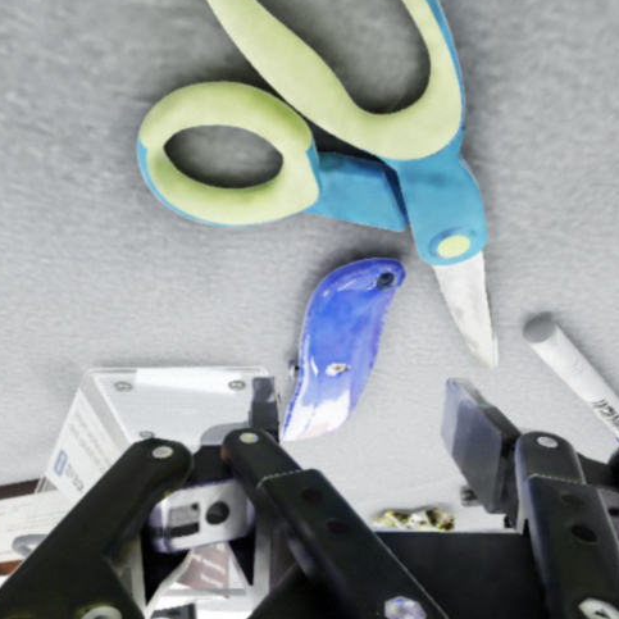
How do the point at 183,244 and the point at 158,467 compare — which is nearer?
the point at 158,467

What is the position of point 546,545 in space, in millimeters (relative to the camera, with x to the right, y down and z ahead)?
(36, 36, 85)

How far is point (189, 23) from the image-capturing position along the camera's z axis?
12.4 cm

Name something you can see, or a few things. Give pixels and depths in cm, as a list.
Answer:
- blue box cutter (332, 372): 22.5 cm

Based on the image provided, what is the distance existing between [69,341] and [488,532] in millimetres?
182

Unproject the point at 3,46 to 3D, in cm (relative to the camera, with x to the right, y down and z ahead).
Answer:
(-7.4, -6.3, 12.6)

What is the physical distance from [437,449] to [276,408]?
209 millimetres

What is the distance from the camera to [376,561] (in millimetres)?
78

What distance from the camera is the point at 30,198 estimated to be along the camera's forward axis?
16.0cm

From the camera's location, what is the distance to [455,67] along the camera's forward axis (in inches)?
4.79

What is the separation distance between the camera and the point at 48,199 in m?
0.161

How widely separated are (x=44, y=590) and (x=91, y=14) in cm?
11.7

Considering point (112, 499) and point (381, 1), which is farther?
point (381, 1)

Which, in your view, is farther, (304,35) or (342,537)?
(304,35)

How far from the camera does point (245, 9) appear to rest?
0.109 metres

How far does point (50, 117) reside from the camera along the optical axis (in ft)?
0.461

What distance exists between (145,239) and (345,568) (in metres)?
0.132

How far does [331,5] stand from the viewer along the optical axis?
12.3cm
